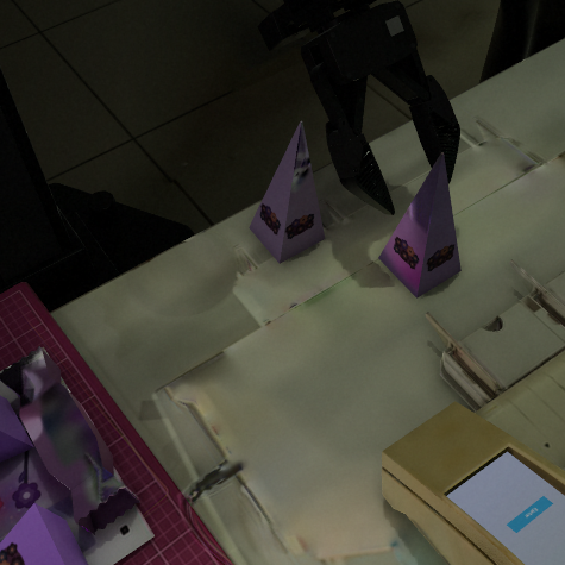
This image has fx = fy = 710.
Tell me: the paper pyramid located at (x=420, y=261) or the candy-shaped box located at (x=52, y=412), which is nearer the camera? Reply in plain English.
Going with the candy-shaped box.
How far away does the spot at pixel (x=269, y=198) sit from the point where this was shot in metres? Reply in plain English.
I'd say 0.691 metres.
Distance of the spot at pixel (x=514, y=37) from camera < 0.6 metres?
No.
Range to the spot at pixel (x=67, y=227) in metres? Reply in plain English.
The camera is 1.200 metres from the spot at pixel (x=67, y=227).
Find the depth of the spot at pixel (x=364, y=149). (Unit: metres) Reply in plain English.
I'd estimate 0.618 metres.
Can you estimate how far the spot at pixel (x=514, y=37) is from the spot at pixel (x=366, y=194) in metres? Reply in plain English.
Approximately 0.386 metres.
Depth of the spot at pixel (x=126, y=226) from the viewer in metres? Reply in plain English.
It's roughly 1.342 metres from the lens.
